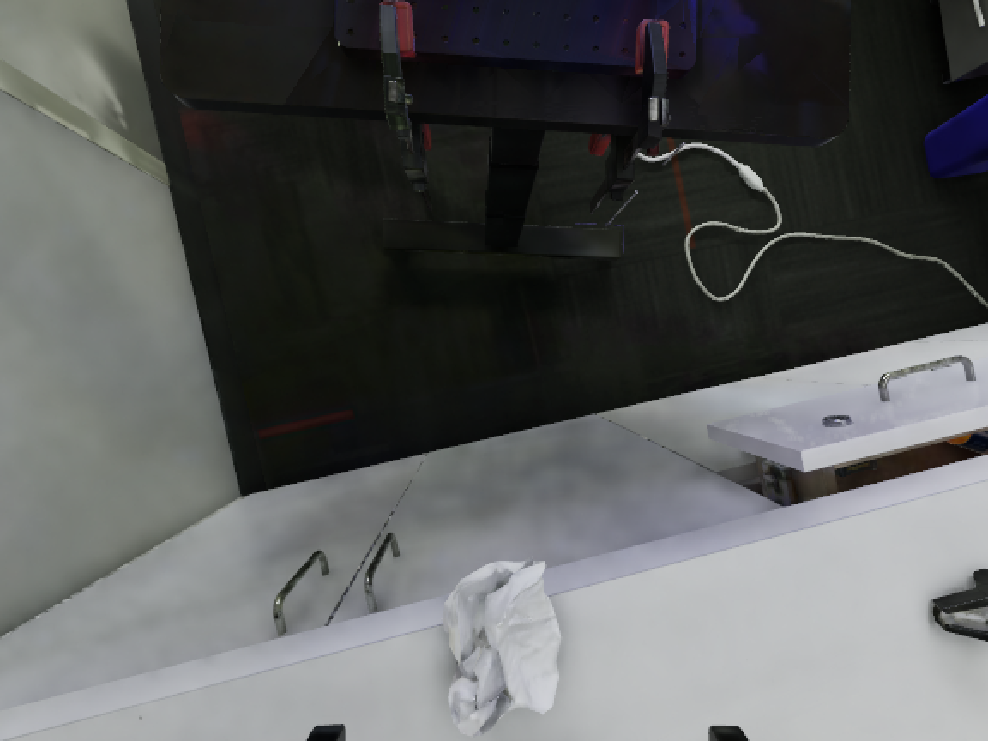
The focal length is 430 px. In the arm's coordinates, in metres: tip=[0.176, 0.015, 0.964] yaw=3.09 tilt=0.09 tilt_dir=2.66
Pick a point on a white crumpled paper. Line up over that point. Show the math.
White crumpled paper: at (524, 669)
Going straight down, the gripper lands at: (486, 394)
Error right in the picture ≈ 0.014 m
Error up in the picture ≈ -0.092 m
Picture right, in the arm's axes = (cos(yaw), sin(yaw)) = (cos(3.09), sin(3.09)) = (-0.999, 0.052)
Picture up, in the arm's axes = (-sin(yaw), cos(yaw)) = (-0.052, -0.999)
Move = error right * picture right + error up * picture up = 0.014 * (-0.999, 0.052) + (-0.092) * (-0.052, -0.999) = (-0.009, 0.093) m
Goal = tip + move = (0.176, 0.015) + (-0.009, 0.093) = (0.167, 0.108) m
Distance to move = sqrt((-0.009)^2 + 0.093^2) = 0.093 m
Lined up before the move (within 0.02 m)? 0.093 >= 0.02, so no
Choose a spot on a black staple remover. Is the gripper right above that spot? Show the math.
Black staple remover: at (976, 601)
Going straight down, the gripper lands at: (486, 394)
Error right in the picture ≈ 0.338 m
Error up in the picture ≈ -0.076 m
Picture right, in the arm's axes = (cos(yaw), sin(yaw)) = (cos(3.09), sin(3.09)) = (-0.999, 0.052)
Picture up, in the arm's axes = (-sin(yaw), cos(yaw)) = (-0.052, -0.999)
Move = error right * picture right + error up * picture up = 0.338 * (-0.999, 0.052) + (-0.076) * (-0.052, -0.999) = (-0.334, 0.093) m
Goal = tip + move = (0.176, 0.015) + (-0.334, 0.093) = (-0.158, 0.108) m
Distance to move = sqrt((-0.334)^2 + 0.093^2) = 0.347 m
Lined up (within 0.02 m)? 0.347 >= 0.02, so no
